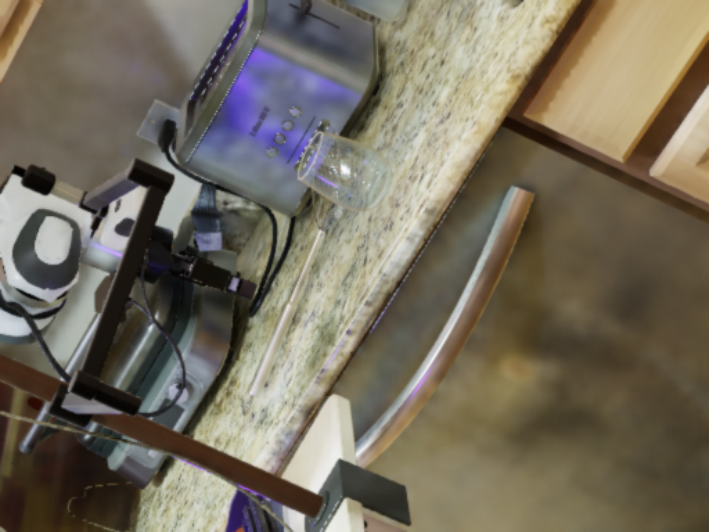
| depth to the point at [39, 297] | 10.2 feet |
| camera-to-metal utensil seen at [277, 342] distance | 10.7 feet |
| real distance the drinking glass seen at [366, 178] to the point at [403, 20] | 1.3 feet |
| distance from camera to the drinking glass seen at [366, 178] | 10.1 feet |
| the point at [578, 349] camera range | 10.2 feet |
